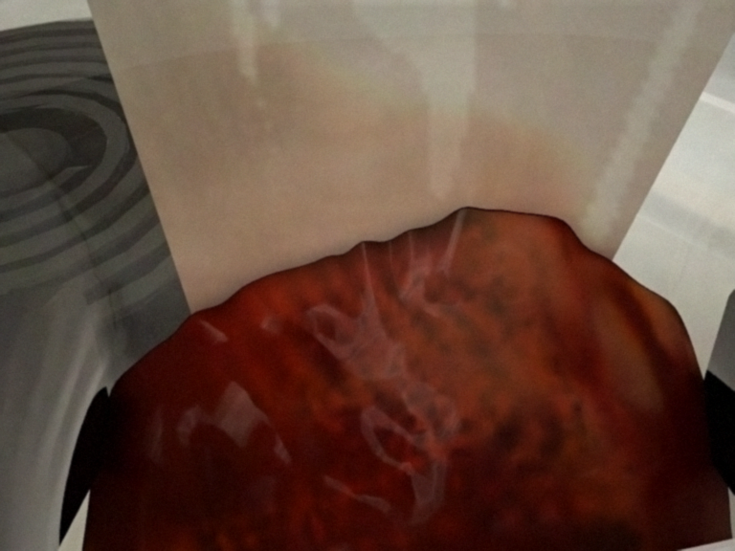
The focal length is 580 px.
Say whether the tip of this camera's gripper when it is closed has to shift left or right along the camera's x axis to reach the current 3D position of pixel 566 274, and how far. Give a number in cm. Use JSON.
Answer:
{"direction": "right", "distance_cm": 1.9}

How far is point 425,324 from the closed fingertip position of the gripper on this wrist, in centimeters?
0.6

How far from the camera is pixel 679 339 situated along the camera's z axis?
68 mm

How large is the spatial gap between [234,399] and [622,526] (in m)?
0.044

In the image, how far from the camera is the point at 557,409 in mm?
64

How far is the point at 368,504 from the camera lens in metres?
0.063

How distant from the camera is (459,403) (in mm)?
64

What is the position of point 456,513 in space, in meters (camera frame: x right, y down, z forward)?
(0.010, 0.025, 0.062)

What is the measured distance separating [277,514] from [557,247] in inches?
1.71

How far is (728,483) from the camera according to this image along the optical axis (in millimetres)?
64

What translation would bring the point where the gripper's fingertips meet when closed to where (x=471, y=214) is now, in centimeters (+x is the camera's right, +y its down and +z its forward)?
(0.8, -1.4, -0.6)

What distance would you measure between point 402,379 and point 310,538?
0.065 ft

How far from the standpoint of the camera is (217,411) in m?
0.067

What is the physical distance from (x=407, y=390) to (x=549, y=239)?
0.079 ft

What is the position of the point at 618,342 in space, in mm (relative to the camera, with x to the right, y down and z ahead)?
(29, 8, 68)

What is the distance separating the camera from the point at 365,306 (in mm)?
70

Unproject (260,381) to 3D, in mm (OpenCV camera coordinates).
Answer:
(-12, 12, 67)

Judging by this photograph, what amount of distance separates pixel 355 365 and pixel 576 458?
0.086 feet

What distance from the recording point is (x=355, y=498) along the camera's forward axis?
0.063 meters

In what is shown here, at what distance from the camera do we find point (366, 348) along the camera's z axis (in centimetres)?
6.9

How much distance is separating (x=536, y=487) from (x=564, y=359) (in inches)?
0.56
